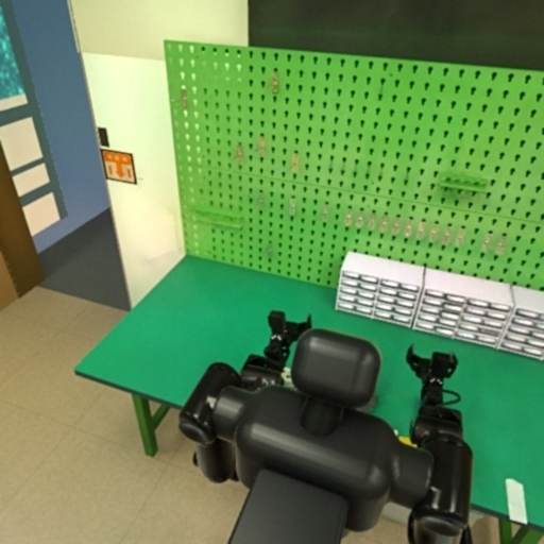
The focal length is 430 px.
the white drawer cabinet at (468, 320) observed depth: 5.7 ft.
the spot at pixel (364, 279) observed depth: 5.9 ft.
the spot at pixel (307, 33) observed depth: 5.2 ft.
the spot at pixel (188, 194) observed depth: 6.8 ft.
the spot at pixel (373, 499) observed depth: 2.3 ft.
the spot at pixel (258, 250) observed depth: 6.9 ft.
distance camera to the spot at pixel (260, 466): 2.5 ft.
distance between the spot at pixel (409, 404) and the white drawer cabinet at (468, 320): 1.5 ft.
